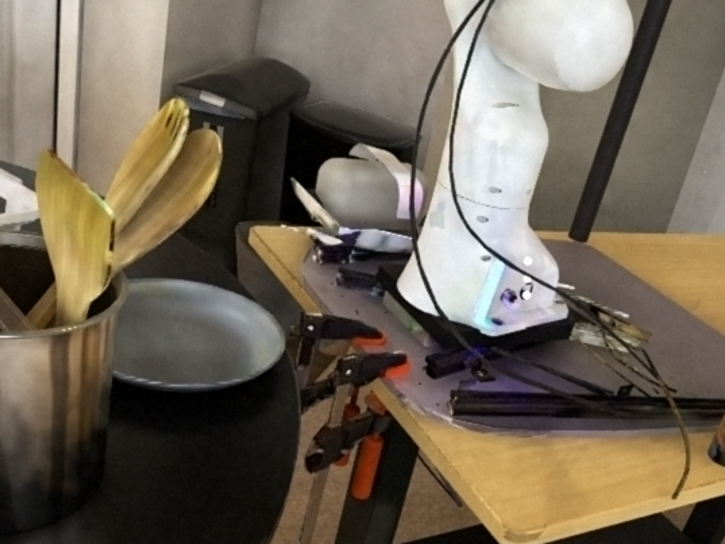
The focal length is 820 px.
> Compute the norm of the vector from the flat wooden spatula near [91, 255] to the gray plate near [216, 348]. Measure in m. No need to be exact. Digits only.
0.37
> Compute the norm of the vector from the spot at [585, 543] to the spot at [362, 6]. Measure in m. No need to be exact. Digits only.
1.72
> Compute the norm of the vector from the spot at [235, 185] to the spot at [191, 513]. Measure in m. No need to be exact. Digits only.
1.70
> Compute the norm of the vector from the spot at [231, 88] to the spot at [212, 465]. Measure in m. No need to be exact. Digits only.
1.63
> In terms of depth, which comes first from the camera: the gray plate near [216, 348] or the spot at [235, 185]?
gray plate near [216, 348]
